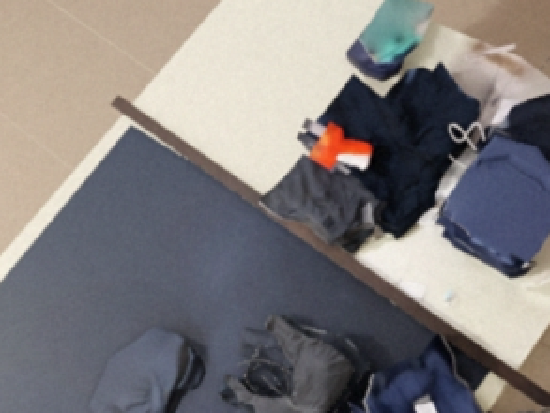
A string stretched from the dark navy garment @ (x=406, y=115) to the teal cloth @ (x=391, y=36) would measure 0.24 metres.
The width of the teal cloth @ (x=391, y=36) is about 0.15 metres.
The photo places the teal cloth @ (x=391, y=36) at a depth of 1.58 metres.
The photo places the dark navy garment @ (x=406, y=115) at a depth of 1.51 metres.
